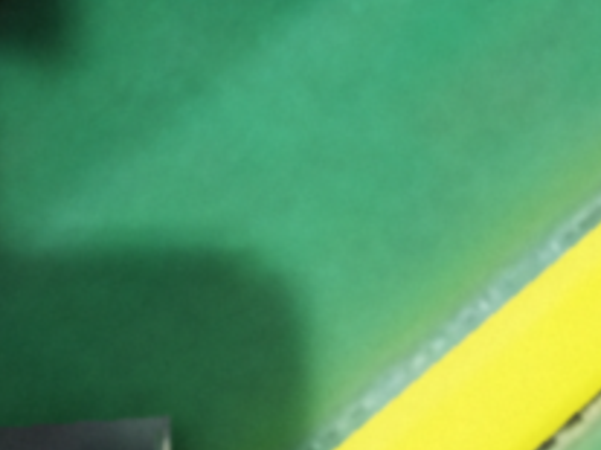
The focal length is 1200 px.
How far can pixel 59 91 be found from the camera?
0.219 m

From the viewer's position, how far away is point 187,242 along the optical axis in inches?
8.27

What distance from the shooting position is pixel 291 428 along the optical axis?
199 millimetres

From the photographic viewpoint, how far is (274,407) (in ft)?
0.657

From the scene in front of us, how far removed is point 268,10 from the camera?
226 mm

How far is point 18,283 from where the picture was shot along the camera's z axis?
0.206 meters

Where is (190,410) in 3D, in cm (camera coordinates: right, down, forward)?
(-1.8, 3.1, 20.0)

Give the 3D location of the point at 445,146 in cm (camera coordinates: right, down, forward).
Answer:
(2.6, -1.4, 21.8)

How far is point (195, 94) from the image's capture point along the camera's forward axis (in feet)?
0.722

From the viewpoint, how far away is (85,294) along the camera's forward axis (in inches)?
8.12

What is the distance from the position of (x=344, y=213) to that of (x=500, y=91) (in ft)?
0.123

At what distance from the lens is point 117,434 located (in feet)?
0.641

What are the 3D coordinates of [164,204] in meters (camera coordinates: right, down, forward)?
(-0.024, -0.003, 0.212)
